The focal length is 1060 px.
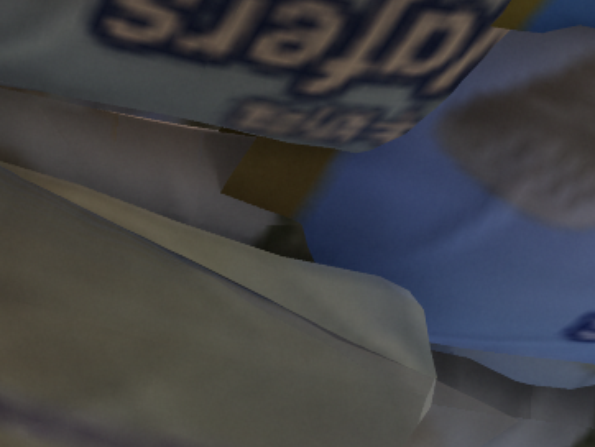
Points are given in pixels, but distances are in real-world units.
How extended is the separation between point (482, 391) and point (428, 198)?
0.047 meters

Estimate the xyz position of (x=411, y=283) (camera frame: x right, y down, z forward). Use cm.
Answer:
(1.5, 0.8, 14.3)

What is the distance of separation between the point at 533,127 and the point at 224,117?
1.42 inches

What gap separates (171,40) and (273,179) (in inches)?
1.38

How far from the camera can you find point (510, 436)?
0.566 ft

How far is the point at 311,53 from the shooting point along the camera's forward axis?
0.108 metres

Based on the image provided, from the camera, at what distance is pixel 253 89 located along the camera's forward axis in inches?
4.40

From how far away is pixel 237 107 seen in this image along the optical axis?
11.6 centimetres

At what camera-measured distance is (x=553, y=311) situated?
0.477 feet

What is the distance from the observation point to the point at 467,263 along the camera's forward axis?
0.456 ft

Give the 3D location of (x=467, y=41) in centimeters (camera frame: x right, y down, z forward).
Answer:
(1.8, -2.0, 11.6)

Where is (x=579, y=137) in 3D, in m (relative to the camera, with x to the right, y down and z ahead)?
(0.032, -0.010, 0.126)

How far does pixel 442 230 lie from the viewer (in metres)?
0.136

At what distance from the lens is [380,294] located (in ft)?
0.429

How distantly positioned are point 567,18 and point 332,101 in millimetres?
27

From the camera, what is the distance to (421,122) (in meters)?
0.127

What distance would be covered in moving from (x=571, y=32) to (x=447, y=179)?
2.3 centimetres
